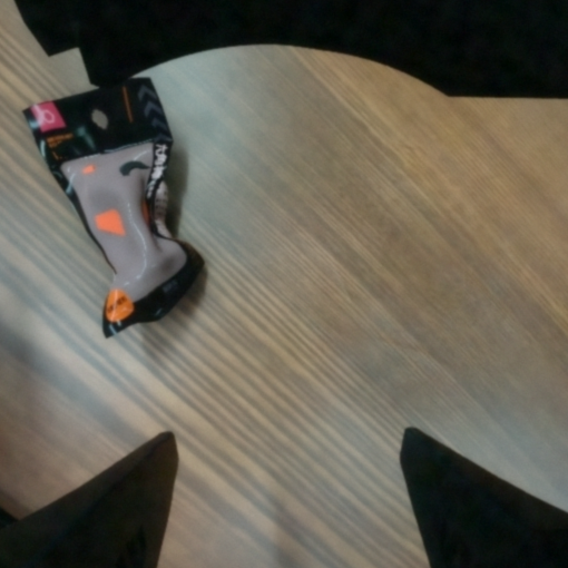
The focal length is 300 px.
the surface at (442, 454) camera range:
7.3 centimetres.
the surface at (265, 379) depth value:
20.2 centimetres.
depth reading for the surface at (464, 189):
21.8 centimetres.
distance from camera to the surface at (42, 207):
20.8 centimetres.
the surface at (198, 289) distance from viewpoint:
20.6 centimetres.
